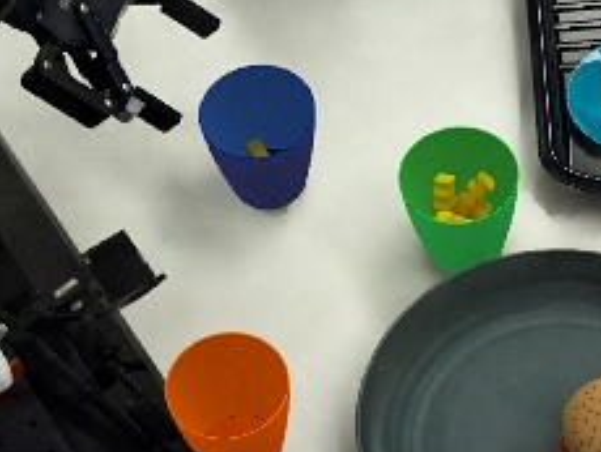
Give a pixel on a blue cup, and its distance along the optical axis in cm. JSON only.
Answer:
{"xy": [283, 176], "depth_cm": 192.4}

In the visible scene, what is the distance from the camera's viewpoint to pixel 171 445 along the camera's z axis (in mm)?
1826

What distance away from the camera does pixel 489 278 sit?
1.89m

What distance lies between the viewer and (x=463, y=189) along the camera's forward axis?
75.67 inches

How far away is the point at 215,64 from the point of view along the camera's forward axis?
2.04 meters

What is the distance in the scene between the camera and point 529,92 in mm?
2003

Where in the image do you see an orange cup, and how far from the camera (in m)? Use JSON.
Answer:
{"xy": [231, 406], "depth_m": 1.871}

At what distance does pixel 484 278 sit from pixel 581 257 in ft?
0.21

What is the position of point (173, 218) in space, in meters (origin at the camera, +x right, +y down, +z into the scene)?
(-0.086, -0.005, 1.973)

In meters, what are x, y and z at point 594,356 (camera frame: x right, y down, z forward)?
(0.188, 0.084, 1.871)

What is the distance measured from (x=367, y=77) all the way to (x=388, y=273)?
16.5 centimetres

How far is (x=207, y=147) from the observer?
200.4 cm

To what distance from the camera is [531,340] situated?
6.176 ft

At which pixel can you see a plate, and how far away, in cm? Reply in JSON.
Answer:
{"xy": [497, 372], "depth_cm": 187.2}

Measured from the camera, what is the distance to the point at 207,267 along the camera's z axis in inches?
76.68
